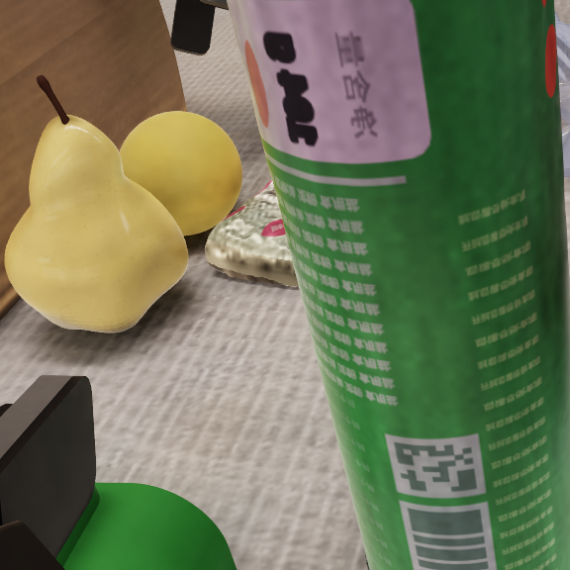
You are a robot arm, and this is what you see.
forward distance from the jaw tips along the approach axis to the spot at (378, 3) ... 1.6 centimeters
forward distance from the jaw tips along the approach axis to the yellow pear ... 21.8 centimeters
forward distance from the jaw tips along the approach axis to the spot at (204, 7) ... 39.7 centimeters
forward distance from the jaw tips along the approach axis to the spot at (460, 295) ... 3.4 centimeters
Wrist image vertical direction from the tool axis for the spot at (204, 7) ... Up
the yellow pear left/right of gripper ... Left
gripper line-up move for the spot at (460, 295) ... Right: 2.2 centimeters, up: 1.3 centimeters
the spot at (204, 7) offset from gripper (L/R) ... Left: 9.2 centimeters
